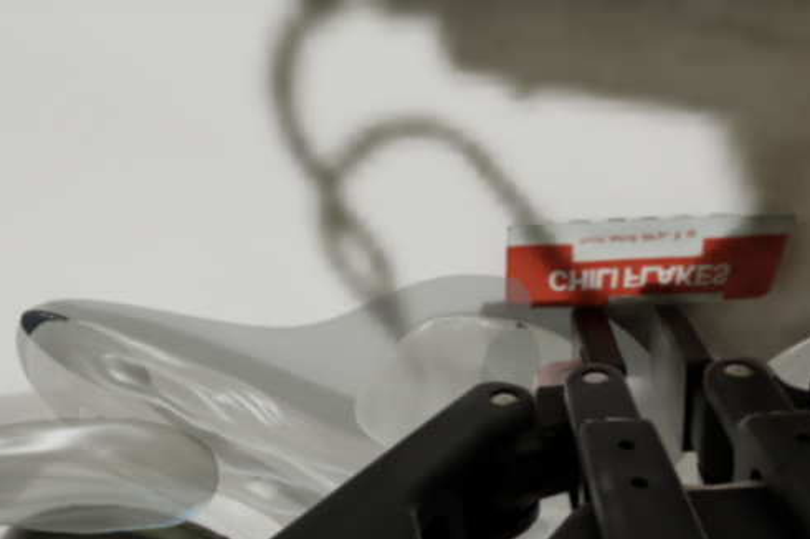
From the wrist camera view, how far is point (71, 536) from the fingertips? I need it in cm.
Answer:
around 18.8 centimeters
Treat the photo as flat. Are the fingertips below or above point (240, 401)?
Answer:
above
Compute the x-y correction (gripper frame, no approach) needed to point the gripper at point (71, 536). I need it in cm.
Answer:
left by 17.1 centimeters / down by 7.5 centimeters
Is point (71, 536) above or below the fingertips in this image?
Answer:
below
